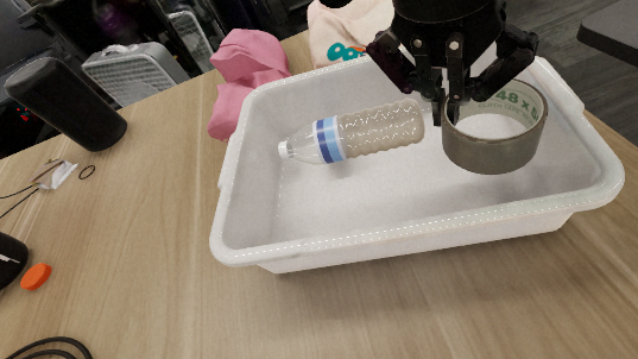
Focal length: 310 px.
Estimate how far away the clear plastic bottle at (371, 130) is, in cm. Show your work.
True size: about 18.3 cm
Endpoints: (287, 151), (422, 118)
Apparent size = sqrt((422 - 287)^2 + (151 - 118)^2) = 139 px
Distance from the camera = focal length * true size / apparent size = 310 * 18.3 / 139 = 40.8 cm
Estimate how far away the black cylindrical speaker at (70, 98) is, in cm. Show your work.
True size: about 10.3 cm
Endpoints: (52, 126), (84, 80)
Apparent size = sqrt((84 - 52)^2 + (126 - 80)^2) = 56 px
Distance from the camera = focal length * true size / apparent size = 310 * 10.3 / 56 = 57.0 cm
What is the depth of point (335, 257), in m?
0.32
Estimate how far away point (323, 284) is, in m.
0.34
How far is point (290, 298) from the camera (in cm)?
34.4
